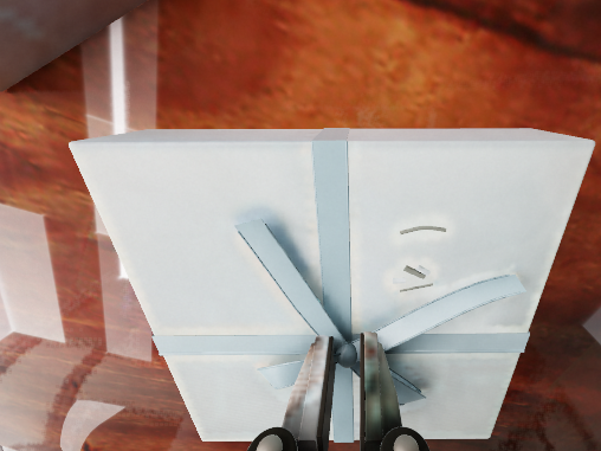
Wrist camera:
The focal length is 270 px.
[INFO] greater camera distance (the spot at pixel [71, 245], the spot at pixel [489, 375]): The spot at pixel [71, 245]
[INFO] camera-nearest of the spot at pixel [211, 366] and the spot at pixel [76, 285]: The spot at pixel [211, 366]
[INFO] the spot at pixel [523, 100] distance to camera: 14 cm
[INFO] sensor-to-spot at pixel [554, 171] distance: 6 cm
[INFO] the spot at pixel [305, 332] depth from viewpoint: 11 cm
